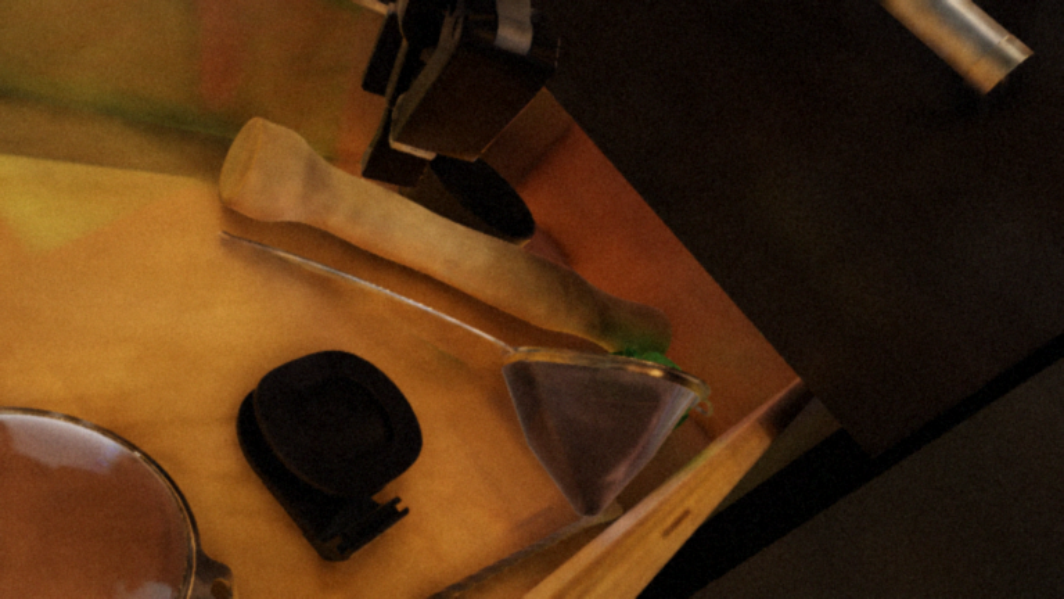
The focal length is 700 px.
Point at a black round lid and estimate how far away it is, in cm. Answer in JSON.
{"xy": [338, 463], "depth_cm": 21.6}
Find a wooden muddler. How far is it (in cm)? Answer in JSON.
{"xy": [477, 265], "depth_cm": 34.8}
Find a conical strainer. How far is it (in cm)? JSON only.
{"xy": [593, 447], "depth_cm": 30.2}
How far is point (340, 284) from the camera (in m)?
0.31
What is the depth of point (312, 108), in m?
0.34
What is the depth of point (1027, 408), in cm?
22.9
